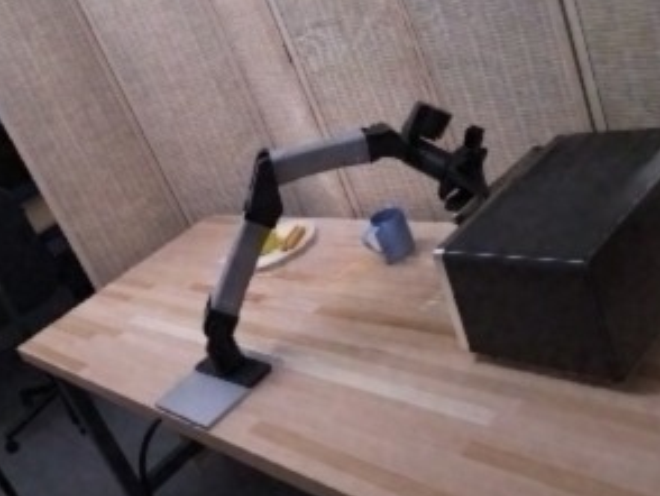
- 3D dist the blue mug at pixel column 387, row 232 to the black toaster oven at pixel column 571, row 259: 2.3 feet.
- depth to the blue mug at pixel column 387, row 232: 5.6 feet.
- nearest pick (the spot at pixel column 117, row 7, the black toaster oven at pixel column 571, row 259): The black toaster oven at pixel column 571, row 259.
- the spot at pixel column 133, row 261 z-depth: 8.0 feet.
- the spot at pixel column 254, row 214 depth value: 4.6 feet.
